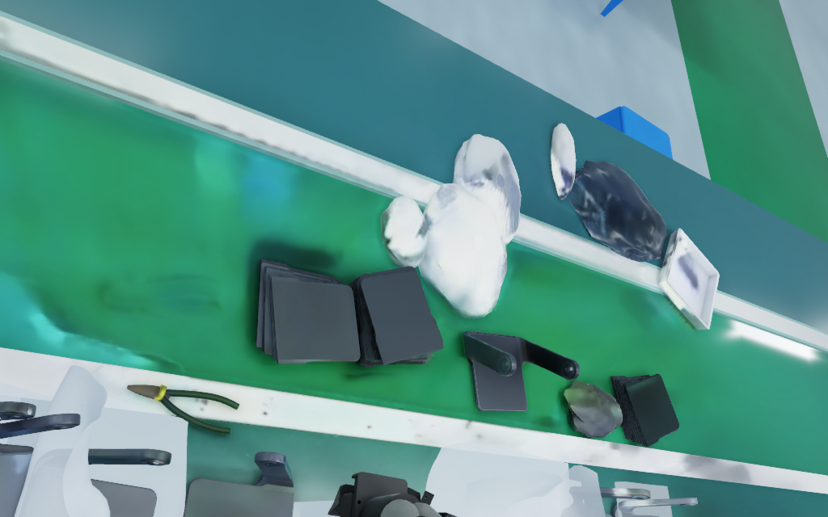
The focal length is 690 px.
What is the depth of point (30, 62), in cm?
95.7
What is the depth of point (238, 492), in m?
0.909
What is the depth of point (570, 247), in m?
1.570
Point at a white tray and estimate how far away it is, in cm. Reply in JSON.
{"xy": [682, 259], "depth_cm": 185.2}
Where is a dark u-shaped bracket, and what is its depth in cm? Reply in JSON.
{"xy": [498, 359], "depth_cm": 118.1}
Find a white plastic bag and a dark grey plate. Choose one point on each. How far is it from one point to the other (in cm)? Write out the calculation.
White plastic bag: pixel (487, 224), depth ≈ 133.2 cm
Dark grey plate: pixel (310, 325), depth ≈ 105.5 cm
Offset across the image ≈ 34.5 cm
Depth offset = 133.2 - 105.5 = 27.7 cm
Distance = √(offset across the image² + depth offset²) = √(34.5² + 27.7²) = 44.2 cm
